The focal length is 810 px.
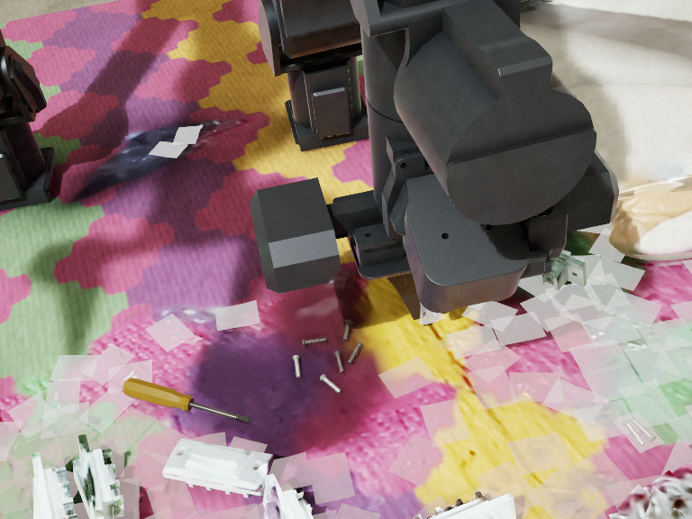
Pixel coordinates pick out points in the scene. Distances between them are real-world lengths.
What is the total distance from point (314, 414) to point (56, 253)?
255 millimetres

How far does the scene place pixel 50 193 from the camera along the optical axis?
654 millimetres

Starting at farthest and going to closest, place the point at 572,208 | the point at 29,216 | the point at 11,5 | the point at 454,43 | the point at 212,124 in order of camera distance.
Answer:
the point at 11,5
the point at 212,124
the point at 29,216
the point at 572,208
the point at 454,43

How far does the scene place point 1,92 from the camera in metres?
0.56

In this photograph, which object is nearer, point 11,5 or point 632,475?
point 632,475

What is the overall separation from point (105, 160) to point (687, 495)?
50.4 cm

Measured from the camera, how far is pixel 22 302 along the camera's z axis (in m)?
0.56

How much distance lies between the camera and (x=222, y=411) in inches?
18.34

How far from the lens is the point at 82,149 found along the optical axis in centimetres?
69.9

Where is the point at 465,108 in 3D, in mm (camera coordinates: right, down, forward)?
(41, -52, 284)

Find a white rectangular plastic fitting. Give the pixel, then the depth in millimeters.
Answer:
(195, 460), 424 millimeters

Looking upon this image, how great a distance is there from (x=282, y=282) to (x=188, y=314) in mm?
148

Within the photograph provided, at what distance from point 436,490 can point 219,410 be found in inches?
5.18

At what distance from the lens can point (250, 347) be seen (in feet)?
1.67

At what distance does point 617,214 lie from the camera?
0.53 metres

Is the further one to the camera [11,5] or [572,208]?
[11,5]

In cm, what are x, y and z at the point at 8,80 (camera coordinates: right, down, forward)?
(-23.9, -12.7, 56.5)

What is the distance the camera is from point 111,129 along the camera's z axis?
71.8 cm
